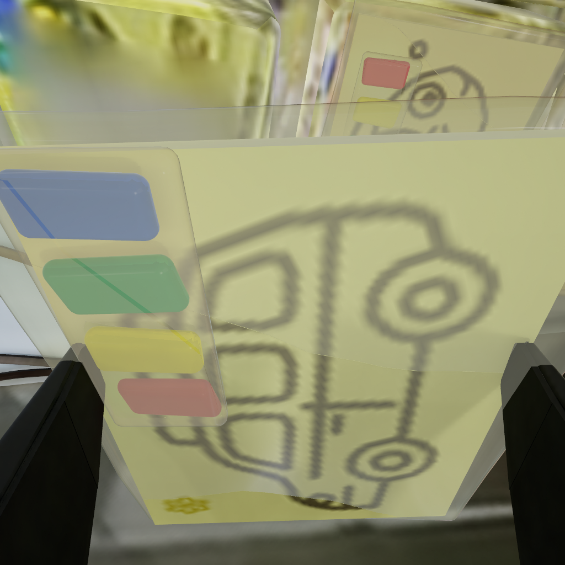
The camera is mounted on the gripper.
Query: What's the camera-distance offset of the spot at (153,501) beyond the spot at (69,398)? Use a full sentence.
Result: Compared with the spot at (69,398), the spot at (153,501) is farther from the lens by 5.2 cm.
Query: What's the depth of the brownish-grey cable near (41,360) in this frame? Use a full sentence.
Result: The brownish-grey cable near (41,360) appears at a camera distance of 40.9 cm.
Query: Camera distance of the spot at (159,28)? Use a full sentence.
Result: The camera's distance to the spot at (159,28) comes out to 16.6 cm.
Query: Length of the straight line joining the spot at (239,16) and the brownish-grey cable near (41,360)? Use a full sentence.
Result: The Euclidean distance from the spot at (239,16) to the brownish-grey cable near (41,360) measures 34.9 cm.
